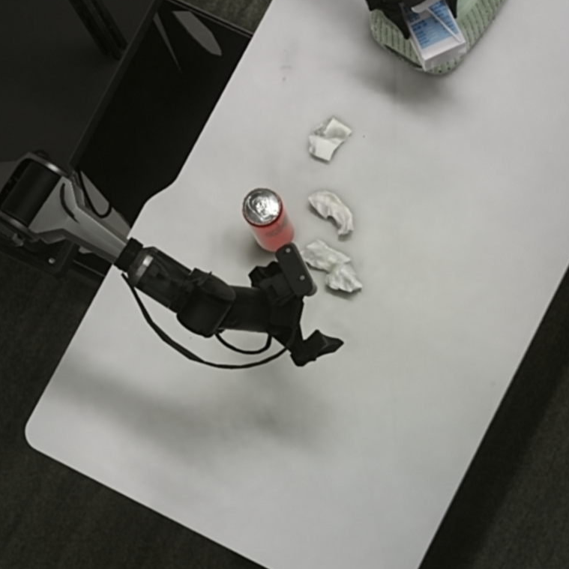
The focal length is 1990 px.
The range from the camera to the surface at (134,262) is 246 centimetres.
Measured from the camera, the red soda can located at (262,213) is 274 centimetres away.
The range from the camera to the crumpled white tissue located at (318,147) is 288 centimetres.
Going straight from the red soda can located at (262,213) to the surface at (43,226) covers 39 centimetres.
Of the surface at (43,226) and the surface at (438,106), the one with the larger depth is the surface at (438,106).
